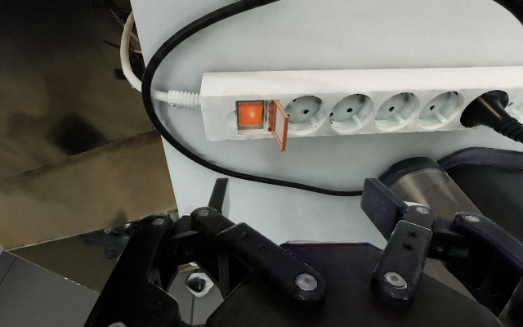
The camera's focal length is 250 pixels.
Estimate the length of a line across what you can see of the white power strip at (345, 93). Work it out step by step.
Actual size ≈ 5.9 cm
Opposite edges: (345, 69), (346, 134)
Apparent size = √((346 − 345)² + (134 − 69)²) = 65 px
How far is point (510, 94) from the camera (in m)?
0.221
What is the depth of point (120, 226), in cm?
77.7
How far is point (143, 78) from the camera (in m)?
0.201
